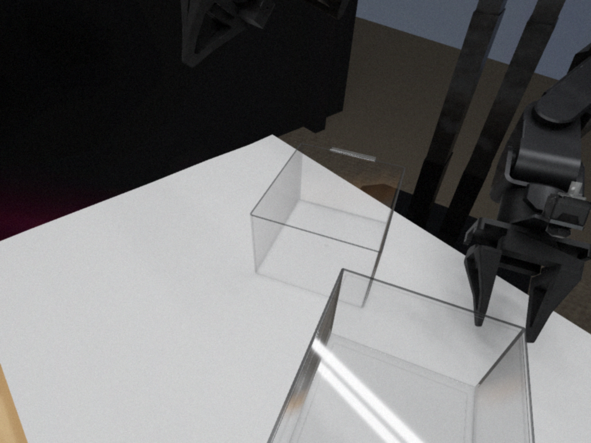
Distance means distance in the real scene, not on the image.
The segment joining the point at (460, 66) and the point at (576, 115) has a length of 42.3 centimetres.
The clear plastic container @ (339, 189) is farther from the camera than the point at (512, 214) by 15.8 centimetres.
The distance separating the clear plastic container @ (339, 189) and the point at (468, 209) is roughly 53.4 centimetres.
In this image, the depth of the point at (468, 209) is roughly 93.7 centimetres.
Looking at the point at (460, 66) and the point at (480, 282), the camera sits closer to the point at (480, 282).
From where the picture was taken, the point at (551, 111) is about 40.8 centimetres away.
